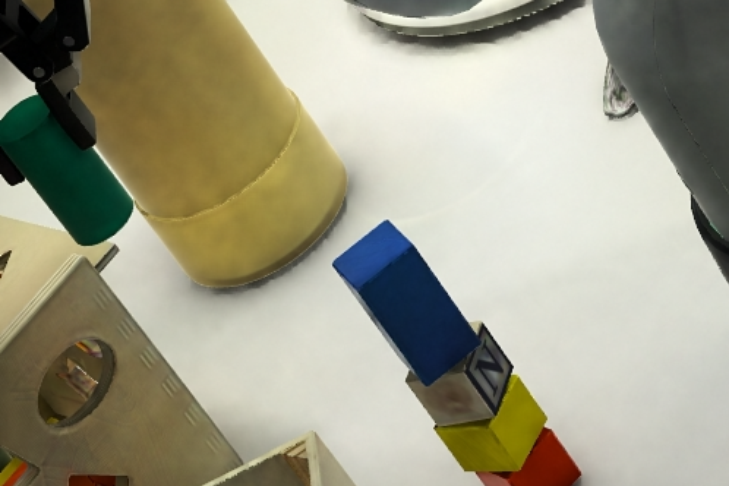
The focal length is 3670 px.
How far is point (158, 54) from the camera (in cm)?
168.8
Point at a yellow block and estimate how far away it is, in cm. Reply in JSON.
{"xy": [485, 441], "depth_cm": 150.5}
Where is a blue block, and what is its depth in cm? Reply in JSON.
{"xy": [420, 347], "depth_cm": 147.6}
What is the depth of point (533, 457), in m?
1.520
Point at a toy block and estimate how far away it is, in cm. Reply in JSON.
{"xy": [491, 374], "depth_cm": 149.9}
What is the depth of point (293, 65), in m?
1.895
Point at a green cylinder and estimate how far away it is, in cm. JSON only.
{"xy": [38, 152], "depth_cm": 149.5}
